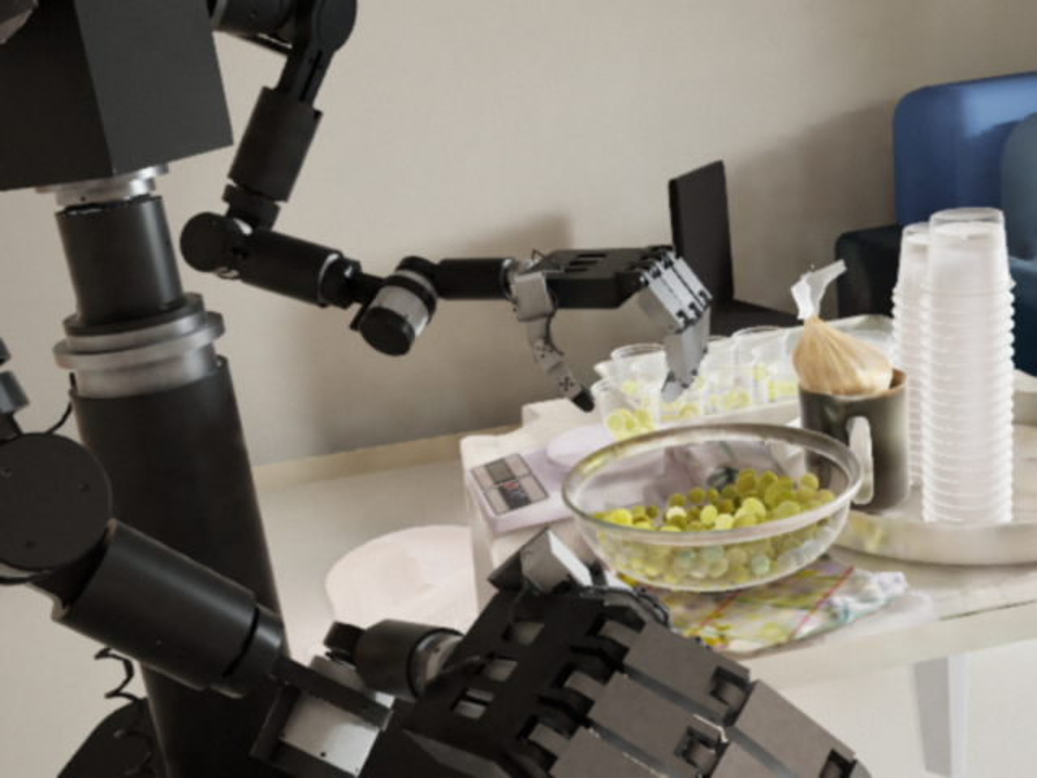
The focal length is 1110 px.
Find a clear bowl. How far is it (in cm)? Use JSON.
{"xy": [601, 478], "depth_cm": 106.6}
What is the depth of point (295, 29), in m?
1.386
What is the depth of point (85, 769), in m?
1.413
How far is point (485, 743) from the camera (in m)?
0.559
